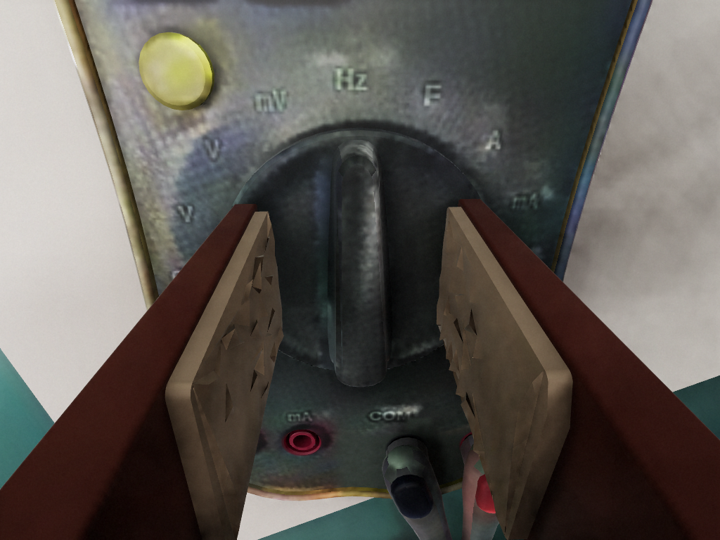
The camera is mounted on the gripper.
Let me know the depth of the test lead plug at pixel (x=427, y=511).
Estimated at 9.3 cm.

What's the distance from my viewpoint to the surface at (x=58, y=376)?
That's 13.8 cm.

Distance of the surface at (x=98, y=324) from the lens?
13.4 cm.

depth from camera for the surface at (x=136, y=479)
2.9 cm from the camera.

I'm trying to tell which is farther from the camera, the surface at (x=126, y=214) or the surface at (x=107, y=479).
I think the surface at (x=126, y=214).

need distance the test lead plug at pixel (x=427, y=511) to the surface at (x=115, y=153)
About 9.2 cm apart.

